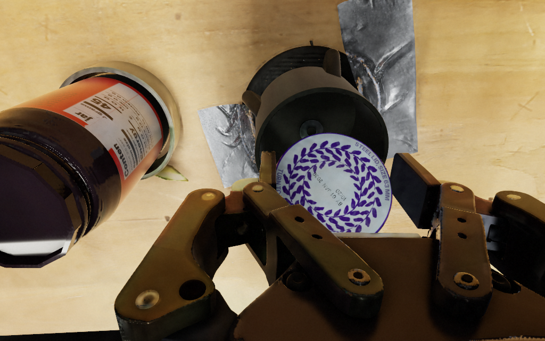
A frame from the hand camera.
Could you check which is nearer to the camera, the tape roll core @ x=156, y=88 or pixel x=183, y=256?
[a] pixel x=183, y=256 [b] the tape roll core @ x=156, y=88
[a] pixel x=183, y=256
Could you check which is nearer to the camera, pixel x=58, y=233 or pixel x=132, y=286?
[a] pixel x=58, y=233 [b] pixel x=132, y=286
[b] pixel x=132, y=286
Could you check which is nearer to the camera, pixel x=91, y=60 or pixel x=288, y=333?
[a] pixel x=91, y=60 [b] pixel x=288, y=333
[b] pixel x=288, y=333
Could you check which is nearer to the camera, pixel x=406, y=301 or pixel x=63, y=157?
[a] pixel x=63, y=157 [b] pixel x=406, y=301
[b] pixel x=406, y=301
